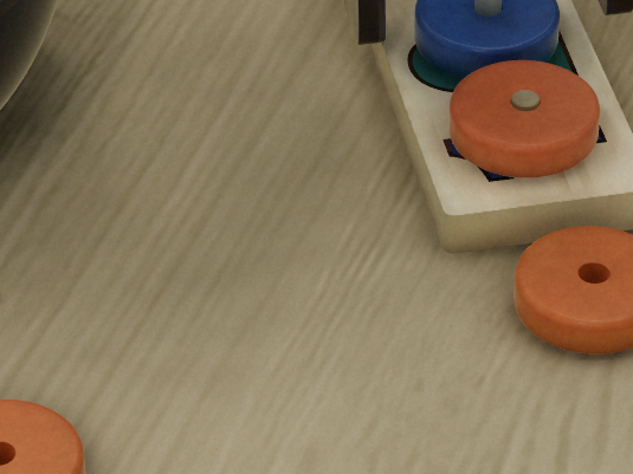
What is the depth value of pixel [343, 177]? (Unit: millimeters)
Approx. 742 mm

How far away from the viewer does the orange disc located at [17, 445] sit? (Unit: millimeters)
Approx. 653 mm

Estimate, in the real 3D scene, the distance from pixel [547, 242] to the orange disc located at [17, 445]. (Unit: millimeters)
Approx. 140 mm

